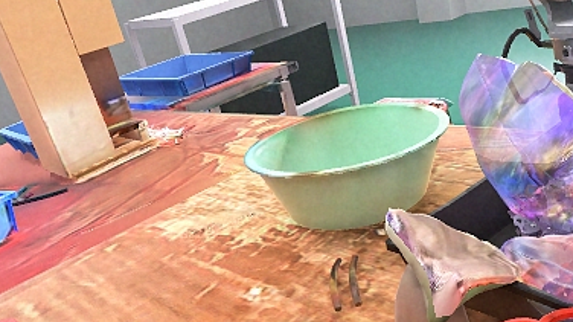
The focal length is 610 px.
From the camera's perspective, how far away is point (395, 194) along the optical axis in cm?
73.6

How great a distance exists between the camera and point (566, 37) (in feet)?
1.930

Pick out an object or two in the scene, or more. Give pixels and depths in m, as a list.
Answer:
- pale green basin [364, 159]: 0.931 m

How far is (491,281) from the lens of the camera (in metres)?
0.450

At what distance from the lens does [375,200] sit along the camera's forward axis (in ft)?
2.395

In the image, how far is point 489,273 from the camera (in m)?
0.455

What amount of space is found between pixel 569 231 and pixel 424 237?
0.156 meters

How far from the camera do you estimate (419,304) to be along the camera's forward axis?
483 mm

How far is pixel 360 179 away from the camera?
705 millimetres

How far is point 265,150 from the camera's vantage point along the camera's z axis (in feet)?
2.867

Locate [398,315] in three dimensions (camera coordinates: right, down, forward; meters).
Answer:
(0.095, 0.130, 0.506)

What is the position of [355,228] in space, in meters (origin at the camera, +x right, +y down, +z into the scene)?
(0.088, 0.085, 0.760)
